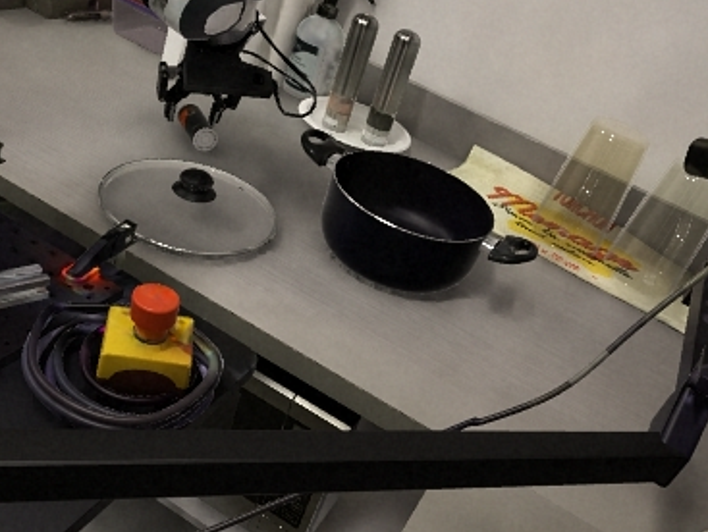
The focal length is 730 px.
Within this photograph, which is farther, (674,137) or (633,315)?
(674,137)

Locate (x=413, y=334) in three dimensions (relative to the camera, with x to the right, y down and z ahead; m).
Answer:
(0.078, 0.090, 0.941)

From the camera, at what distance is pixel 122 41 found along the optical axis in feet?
4.82

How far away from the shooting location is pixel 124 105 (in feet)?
4.06

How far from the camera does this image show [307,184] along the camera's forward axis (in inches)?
47.33

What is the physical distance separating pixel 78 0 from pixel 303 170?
2.106 ft

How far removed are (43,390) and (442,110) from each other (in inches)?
41.81

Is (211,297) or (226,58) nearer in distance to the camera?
(211,297)

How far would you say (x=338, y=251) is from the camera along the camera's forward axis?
1004mm

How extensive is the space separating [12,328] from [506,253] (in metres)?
0.61

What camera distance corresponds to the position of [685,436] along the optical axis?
0.44 m

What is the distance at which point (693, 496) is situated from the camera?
0.84 metres

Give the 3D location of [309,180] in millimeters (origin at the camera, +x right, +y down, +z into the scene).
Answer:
(-74, -142, 1216)

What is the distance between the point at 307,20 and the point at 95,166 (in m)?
0.59

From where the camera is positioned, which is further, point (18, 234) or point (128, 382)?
point (18, 234)

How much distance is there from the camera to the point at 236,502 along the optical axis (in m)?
1.08

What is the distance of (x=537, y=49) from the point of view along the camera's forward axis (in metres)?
1.37
